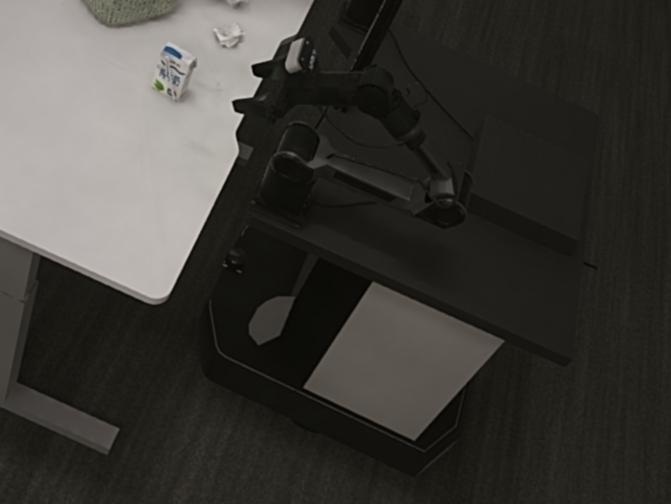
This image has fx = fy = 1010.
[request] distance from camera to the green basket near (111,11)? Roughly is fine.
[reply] Approximately 2.0 m.
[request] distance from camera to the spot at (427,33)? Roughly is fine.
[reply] Approximately 3.6 m.
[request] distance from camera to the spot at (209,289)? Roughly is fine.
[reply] Approximately 2.7 m.
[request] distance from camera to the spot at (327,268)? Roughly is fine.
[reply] Approximately 2.2 m.
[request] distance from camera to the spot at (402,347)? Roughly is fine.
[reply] Approximately 2.2 m.
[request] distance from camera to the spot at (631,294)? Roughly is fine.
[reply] Approximately 3.2 m.
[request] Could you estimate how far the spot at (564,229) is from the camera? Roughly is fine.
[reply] Approximately 2.0 m.
